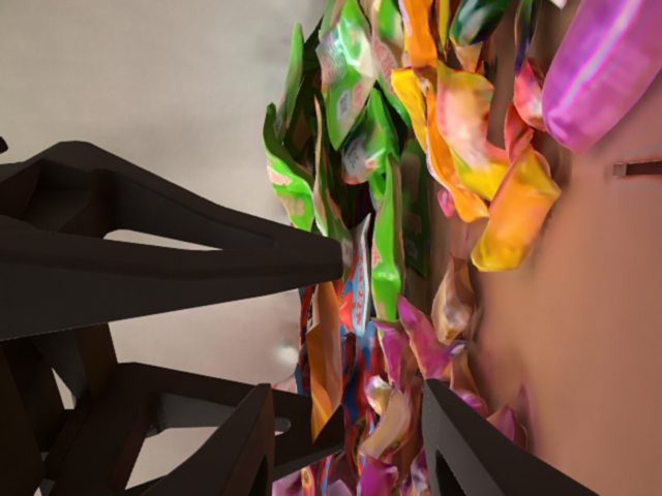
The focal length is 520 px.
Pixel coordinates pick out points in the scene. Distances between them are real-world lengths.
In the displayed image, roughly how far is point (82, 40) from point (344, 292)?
54.0 cm

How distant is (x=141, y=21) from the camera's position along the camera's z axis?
709mm

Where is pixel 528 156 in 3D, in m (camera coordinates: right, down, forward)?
(0.073, -0.034, 0.192)

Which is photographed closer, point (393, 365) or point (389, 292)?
point (393, 365)

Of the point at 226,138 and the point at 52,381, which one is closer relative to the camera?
the point at 52,381

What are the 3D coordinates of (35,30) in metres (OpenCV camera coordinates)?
(-0.418, -0.308, 0.740)

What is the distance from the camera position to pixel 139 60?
72.3cm

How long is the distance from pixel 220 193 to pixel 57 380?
444mm

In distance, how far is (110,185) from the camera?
0.13m

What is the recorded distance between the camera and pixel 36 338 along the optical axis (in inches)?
5.73

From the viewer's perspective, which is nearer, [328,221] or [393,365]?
[393,365]

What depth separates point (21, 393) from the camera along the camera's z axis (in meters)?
0.16

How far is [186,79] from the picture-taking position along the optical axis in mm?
716

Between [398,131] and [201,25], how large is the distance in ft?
1.19

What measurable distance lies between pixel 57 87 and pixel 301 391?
57.5 cm

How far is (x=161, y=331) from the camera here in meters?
0.81

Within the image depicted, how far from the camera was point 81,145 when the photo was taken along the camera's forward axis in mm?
136
